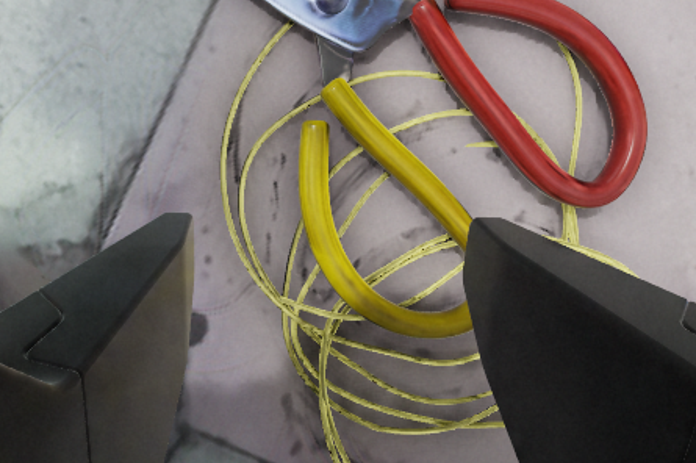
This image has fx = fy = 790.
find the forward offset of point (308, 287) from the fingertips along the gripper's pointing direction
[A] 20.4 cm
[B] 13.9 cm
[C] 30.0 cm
[B] 13.9 cm

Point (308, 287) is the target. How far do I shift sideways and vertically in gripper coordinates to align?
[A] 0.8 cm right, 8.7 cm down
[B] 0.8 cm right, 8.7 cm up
[A] 0.8 cm right, 8.7 cm down

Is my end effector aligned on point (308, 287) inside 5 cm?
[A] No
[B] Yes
[A] No

